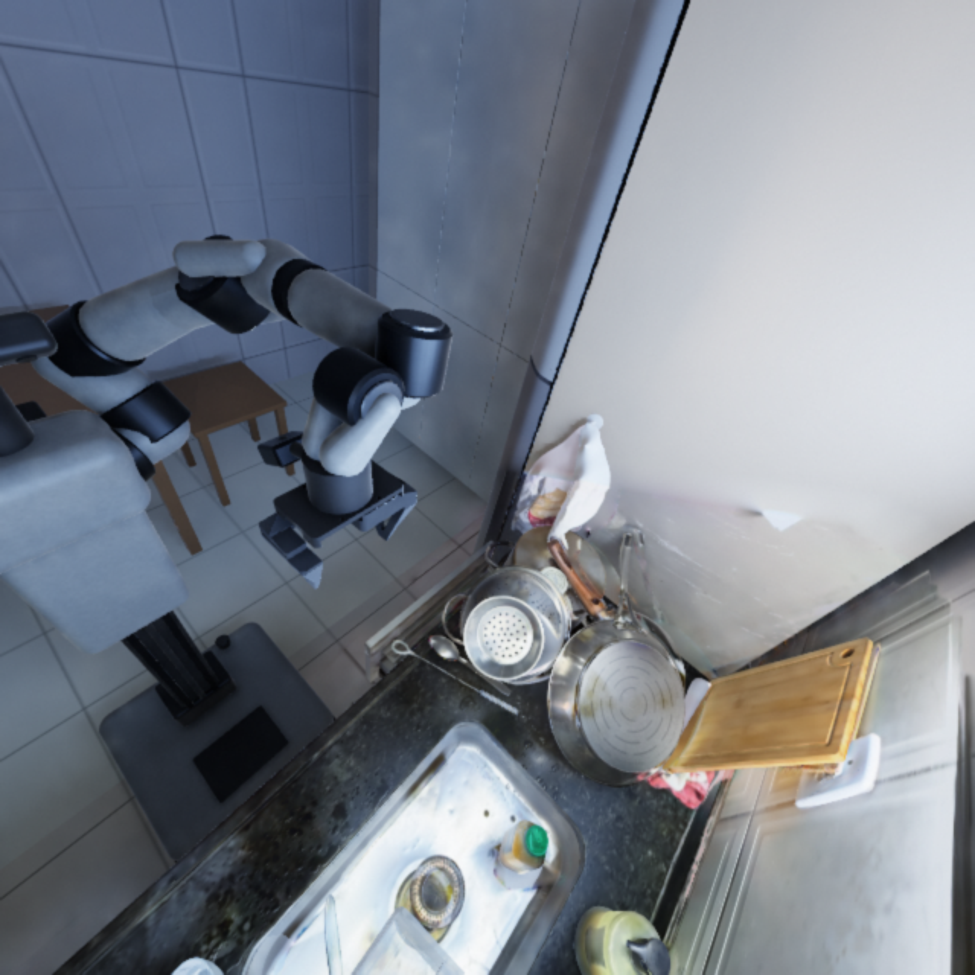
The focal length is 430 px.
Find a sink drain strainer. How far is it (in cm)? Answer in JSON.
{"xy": [430, 895], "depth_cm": 71.0}
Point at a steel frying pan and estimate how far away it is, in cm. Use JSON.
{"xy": [613, 712], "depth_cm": 74.3}
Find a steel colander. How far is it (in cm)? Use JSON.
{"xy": [505, 619], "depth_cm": 74.7}
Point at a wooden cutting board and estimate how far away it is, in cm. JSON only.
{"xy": [738, 727], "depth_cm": 71.9}
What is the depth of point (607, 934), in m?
0.549
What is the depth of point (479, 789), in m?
0.825
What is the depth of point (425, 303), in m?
1.980
